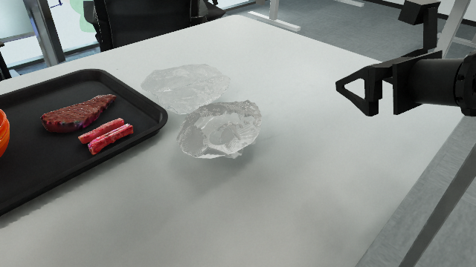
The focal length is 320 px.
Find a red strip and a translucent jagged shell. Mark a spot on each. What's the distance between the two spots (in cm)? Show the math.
Red strip: at (94, 150), depth ≈ 53.5 cm
Translucent jagged shell: at (235, 124), depth ≈ 52.5 cm
Gap in the image plane ≈ 24.0 cm
Depth gap = 53.5 - 52.5 = 1.0 cm
Straight-line distance = sqrt(gap in the image plane^2 + depth gap^2) = sqrt(24.0^2 + 1.0^2) = 24.0 cm
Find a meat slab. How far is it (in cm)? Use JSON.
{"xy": [64, 122], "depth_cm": 57.3}
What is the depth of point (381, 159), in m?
0.560
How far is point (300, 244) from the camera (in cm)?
41.9
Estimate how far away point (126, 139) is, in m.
0.575
